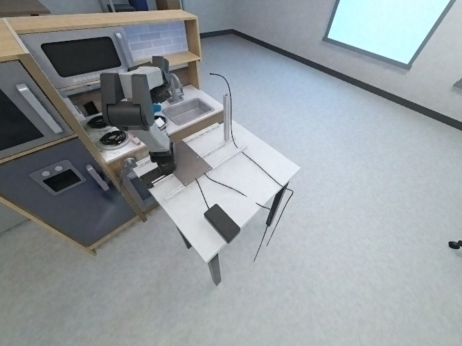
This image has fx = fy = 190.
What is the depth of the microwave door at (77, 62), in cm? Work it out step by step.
Physical size ≈ 20.6 cm
Edges: (75, 29), (79, 83)
Size in pixels = √((79 - 75)² + (83 - 29)²) = 54 px
Distance from the camera = focal length · physical size / size in pixels = 190 · 20.6 / 54 = 72.5 cm
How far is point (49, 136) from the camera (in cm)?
62.9
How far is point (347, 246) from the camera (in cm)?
127.9
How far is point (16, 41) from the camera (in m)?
0.54
